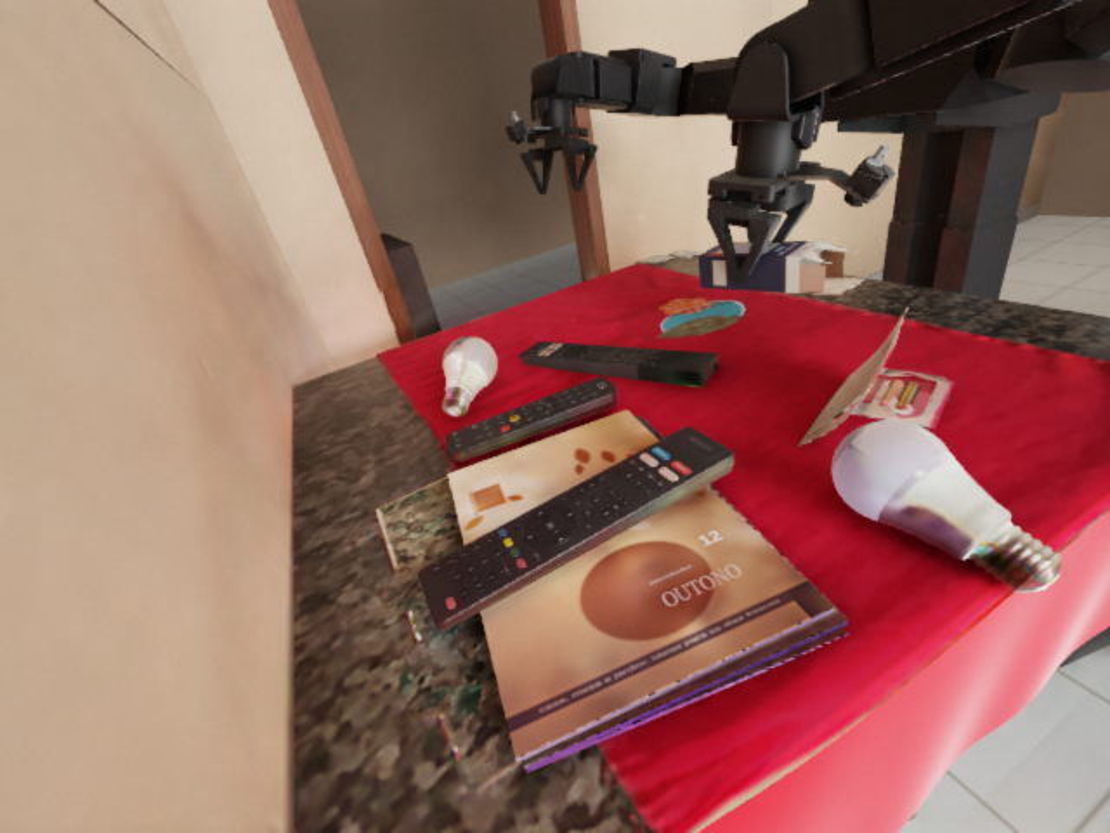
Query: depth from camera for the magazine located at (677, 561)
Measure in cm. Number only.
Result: 28.1
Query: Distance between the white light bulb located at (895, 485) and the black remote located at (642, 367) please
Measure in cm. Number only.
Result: 26.4
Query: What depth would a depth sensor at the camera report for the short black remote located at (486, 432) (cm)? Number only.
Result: 44.4
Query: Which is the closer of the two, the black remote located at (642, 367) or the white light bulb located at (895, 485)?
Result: white light bulb
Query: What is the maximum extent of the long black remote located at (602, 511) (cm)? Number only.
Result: 21.0
